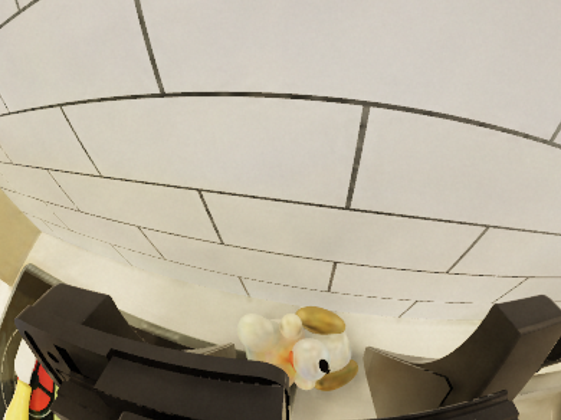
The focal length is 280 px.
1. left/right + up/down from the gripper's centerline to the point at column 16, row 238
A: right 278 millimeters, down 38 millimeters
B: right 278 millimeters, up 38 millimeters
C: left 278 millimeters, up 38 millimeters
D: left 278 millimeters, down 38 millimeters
C: left 278 millimeters, up 38 millimeters
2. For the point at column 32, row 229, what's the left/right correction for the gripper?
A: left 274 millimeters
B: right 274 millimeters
A: left 274 millimeters
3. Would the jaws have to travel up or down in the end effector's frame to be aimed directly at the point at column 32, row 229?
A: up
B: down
A: up
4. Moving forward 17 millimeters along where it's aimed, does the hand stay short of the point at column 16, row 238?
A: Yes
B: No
A: Yes
